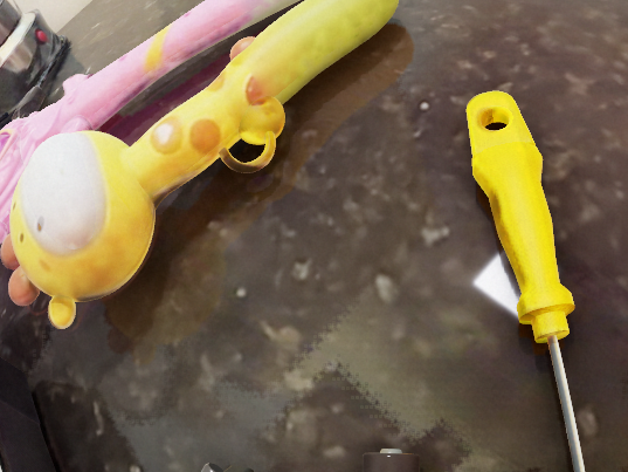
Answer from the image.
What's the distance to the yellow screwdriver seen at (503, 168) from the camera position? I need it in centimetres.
12.2
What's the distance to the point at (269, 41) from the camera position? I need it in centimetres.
17.0
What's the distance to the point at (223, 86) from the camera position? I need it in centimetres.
16.7
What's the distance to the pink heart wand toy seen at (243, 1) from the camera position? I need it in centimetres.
21.5
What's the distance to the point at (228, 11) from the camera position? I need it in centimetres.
21.7
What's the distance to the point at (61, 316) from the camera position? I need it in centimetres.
15.1
